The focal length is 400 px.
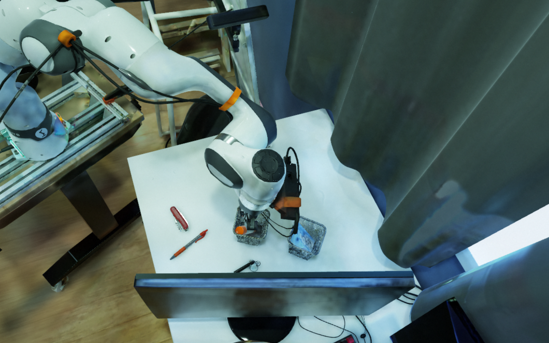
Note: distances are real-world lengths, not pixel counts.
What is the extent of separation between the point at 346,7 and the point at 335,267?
2.496 feet

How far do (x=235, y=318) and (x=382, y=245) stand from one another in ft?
1.53

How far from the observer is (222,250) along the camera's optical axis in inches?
49.39

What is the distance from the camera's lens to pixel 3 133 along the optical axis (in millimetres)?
1203

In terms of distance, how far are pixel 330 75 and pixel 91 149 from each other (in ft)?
2.66

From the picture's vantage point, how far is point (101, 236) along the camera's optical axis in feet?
5.89

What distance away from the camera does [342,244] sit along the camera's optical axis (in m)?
1.30

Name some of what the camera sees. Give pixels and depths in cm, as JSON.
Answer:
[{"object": "black monitor", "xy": [342, 293], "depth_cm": 86.0}, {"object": "mesh container", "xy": [296, 252], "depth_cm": 127.2}]

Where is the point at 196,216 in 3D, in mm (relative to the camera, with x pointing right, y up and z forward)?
(-250, -145, 1298)

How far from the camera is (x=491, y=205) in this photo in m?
0.79

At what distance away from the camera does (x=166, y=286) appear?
0.77 m

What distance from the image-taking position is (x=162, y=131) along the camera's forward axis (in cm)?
224.9

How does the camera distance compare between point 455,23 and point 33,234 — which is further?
point 33,234

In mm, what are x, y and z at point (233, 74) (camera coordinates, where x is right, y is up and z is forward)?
(-261, 615, 2552)

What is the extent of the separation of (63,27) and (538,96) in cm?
79.3

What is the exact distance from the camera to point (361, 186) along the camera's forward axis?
55.71 inches

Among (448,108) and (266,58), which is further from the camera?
(266,58)

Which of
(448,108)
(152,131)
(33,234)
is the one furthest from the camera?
(152,131)
